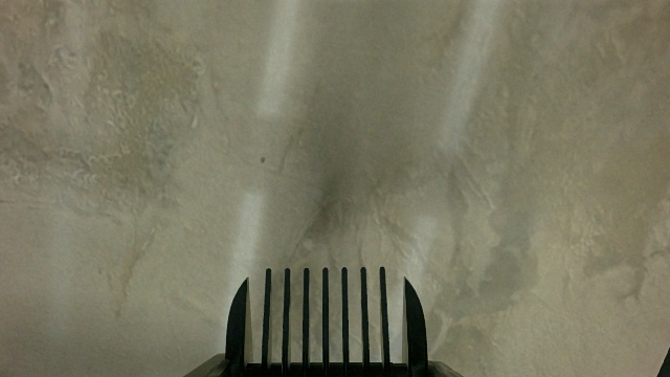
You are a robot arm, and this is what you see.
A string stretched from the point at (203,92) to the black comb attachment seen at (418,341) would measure 118 millimetres.
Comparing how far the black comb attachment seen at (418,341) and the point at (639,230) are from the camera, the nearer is the black comb attachment seen at (418,341).
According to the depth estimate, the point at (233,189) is 177 millimetres from the camera.
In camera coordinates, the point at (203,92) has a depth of 167 millimetres.
